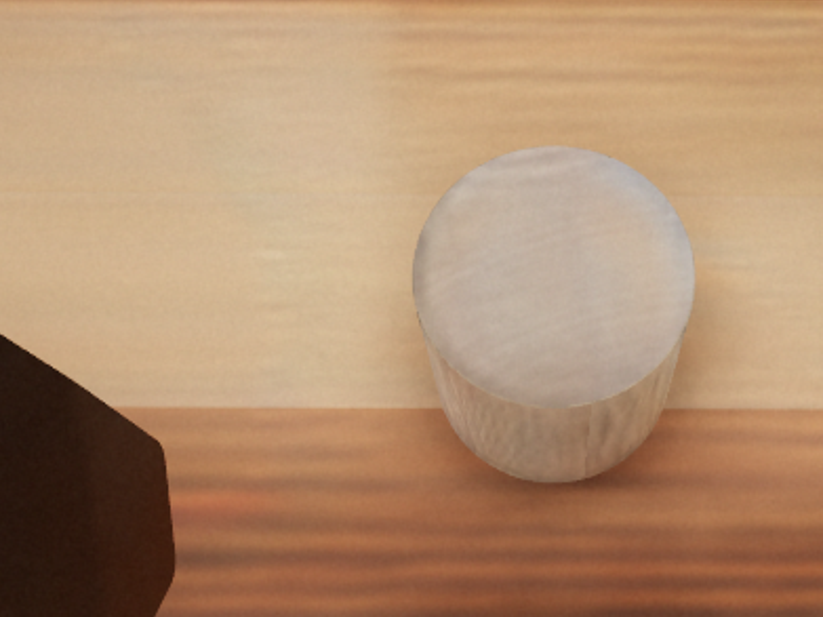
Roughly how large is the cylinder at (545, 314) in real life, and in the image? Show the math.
True span ≈ 2.7 cm
Edge pixels: (425, 345), (696, 277)
Apparent span = √((696 − 425)² + (345 − 277)²) = 279 px
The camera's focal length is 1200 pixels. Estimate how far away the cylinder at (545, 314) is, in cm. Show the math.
Distance = focal length × true span ÷ apparent span = 1200 × 2.7 ÷ 279 = 11.6 cm
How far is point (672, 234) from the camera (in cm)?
12.1
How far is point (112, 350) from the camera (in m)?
0.146
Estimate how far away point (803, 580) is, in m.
0.134
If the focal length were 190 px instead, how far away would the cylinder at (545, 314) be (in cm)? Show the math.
Distance = focal length × true span ÷ apparent span = 190 × 2.7 ÷ 279 = 1.8 cm
